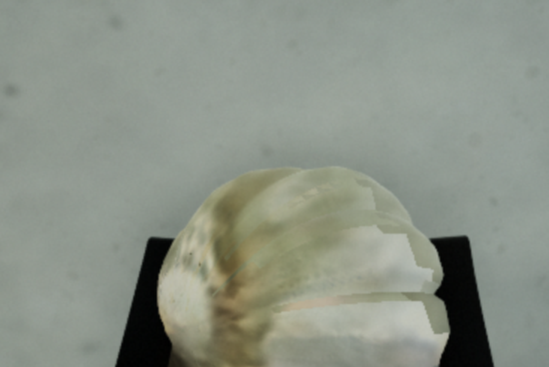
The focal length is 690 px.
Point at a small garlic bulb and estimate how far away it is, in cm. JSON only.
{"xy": [361, 336], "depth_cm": 8.3}
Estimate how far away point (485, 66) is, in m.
0.142
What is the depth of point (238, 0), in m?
0.132
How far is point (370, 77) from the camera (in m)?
0.140
